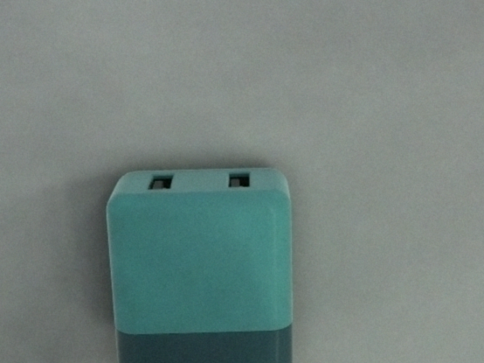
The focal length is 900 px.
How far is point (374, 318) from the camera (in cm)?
23.2
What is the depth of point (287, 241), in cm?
19.9
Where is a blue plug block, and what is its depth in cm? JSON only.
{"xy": [178, 247], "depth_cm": 19.7}
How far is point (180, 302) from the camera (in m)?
0.201
